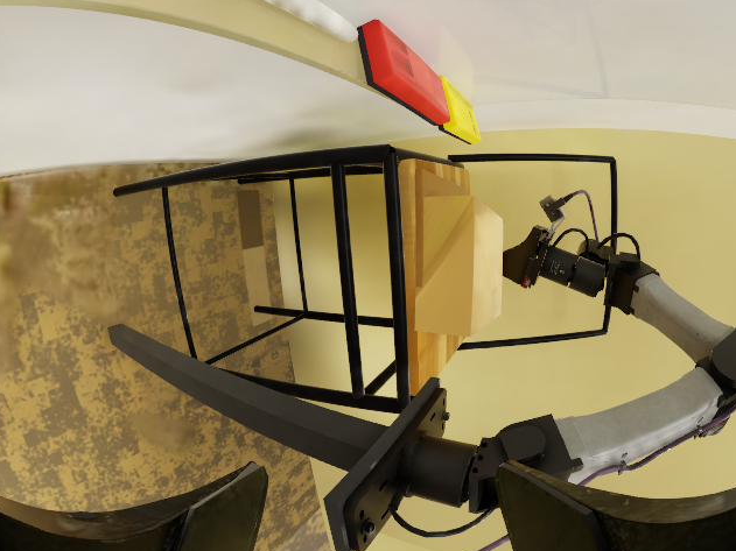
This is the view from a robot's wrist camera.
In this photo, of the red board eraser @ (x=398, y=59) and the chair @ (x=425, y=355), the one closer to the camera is the red board eraser.
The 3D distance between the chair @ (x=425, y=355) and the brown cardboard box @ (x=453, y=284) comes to 12.4 cm.
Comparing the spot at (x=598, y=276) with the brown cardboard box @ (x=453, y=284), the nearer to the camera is the brown cardboard box @ (x=453, y=284).
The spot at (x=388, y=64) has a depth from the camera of 22.4 cm.
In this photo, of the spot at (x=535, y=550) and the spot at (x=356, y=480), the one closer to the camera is the spot at (x=535, y=550).
